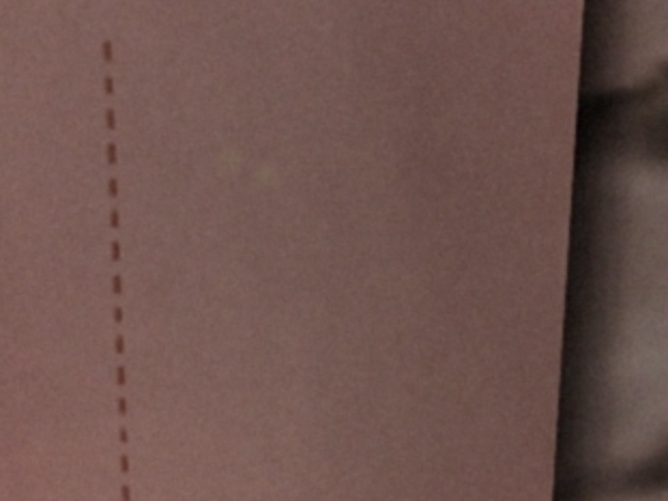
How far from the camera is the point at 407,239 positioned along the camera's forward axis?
0.09 m

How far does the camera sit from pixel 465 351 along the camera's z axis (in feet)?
0.31

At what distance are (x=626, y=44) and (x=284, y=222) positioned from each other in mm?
21

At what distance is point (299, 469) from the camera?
0.318 ft

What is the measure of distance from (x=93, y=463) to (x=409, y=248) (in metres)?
0.02

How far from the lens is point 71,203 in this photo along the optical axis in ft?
0.30

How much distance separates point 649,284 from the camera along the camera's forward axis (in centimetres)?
9.6

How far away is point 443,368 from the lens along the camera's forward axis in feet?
0.31

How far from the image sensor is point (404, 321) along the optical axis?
93 millimetres

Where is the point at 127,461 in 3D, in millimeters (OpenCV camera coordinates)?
(-12, 12, 97)

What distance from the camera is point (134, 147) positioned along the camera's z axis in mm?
90

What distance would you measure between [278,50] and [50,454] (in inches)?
1.10

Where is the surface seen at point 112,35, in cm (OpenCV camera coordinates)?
(-1.2, -1.1, 8.8)

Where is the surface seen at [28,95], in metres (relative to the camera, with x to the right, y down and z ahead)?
(-0.016, -0.008, 0.089)

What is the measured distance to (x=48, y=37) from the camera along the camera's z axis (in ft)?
0.29
